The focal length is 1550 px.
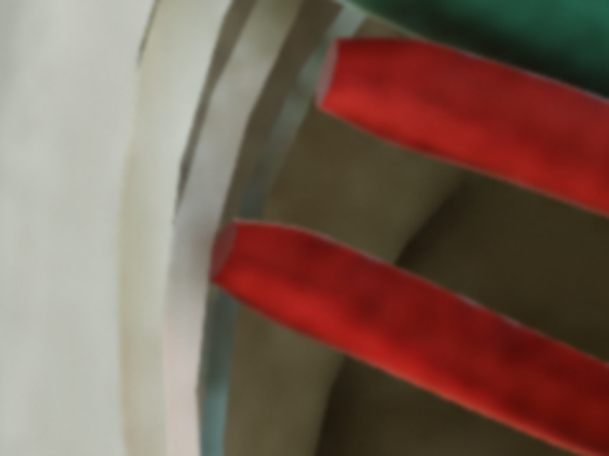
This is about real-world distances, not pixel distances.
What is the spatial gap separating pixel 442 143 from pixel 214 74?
33 mm

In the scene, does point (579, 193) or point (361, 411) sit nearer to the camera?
point (579, 193)

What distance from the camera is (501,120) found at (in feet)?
0.574

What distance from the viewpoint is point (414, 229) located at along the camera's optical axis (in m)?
0.322

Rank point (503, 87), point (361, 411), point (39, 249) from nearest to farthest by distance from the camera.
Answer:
point (39, 249) < point (503, 87) < point (361, 411)

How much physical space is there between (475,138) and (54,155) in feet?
0.192

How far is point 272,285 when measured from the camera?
188 mm

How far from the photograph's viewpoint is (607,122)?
17.8 centimetres

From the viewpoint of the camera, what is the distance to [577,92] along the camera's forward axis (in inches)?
7.03

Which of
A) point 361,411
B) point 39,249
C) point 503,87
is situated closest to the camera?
point 39,249

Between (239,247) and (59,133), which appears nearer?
(59,133)

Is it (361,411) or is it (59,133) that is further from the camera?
(361,411)

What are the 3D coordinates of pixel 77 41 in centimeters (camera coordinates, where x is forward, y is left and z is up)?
(13.9, 2.1, 1.7)

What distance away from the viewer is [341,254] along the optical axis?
0.190 metres

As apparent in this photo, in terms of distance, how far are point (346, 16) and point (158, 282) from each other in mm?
80

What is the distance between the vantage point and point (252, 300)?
190 millimetres

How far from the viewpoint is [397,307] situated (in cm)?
19.2

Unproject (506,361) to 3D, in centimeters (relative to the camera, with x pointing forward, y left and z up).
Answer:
(19.8, -2.5, -1.7)

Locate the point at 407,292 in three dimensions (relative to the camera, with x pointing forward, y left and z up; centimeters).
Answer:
(19.3, -1.3, -0.8)

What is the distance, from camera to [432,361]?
0.196m

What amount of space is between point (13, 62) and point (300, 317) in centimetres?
6.7

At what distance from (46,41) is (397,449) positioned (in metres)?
0.186
